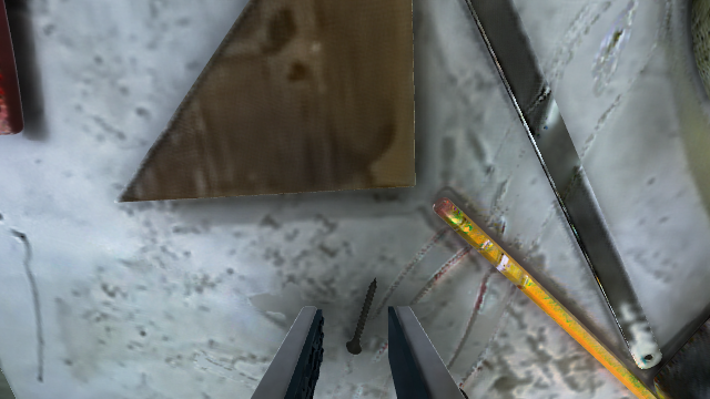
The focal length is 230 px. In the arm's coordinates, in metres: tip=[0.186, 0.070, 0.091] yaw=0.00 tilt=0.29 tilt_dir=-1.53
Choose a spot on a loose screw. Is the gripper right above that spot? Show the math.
Loose screw: at (354, 348)
Going straight down, the gripper lands at: (355, 301)
Gap right in the image ≈ -0.001 m
Gap up in the image ≈ -0.020 m
Image right, in the arm's axes = (cos(yaw), sin(yaw)) = (cos(0.00), sin(0.00)) = (1.000, 0.000)
Image up, in the arm's axes = (-sin(yaw), cos(yaw)) = (0.000, 1.000)
Move = gap right * image right + gap up * image up = -0.001 * (1.000, 0.000) + (-0.020) * (0.000, 1.000) = (-0.001, -0.020) m
Target = tip + move = (0.186, 0.070) + (-0.001, -0.020) = (0.185, 0.050) m
Distance to move = sqrt((-0.001)^2 + (-0.020)^2) = 0.02002 m
Lined up (within 0.02 m)? 0.02002 >= 0.02, so no
